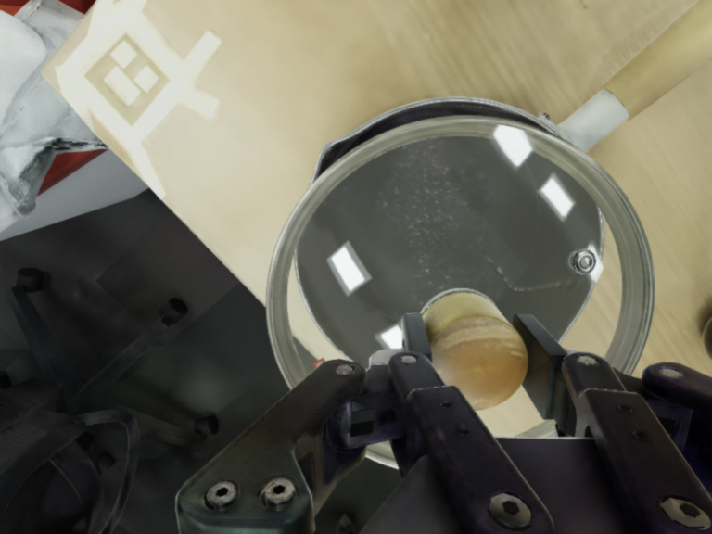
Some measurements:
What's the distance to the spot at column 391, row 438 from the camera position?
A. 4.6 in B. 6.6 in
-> A.
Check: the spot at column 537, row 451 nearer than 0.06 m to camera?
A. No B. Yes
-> A.
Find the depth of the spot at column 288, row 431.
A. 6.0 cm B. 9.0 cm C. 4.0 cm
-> B.
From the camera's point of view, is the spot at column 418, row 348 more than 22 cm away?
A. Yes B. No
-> B.
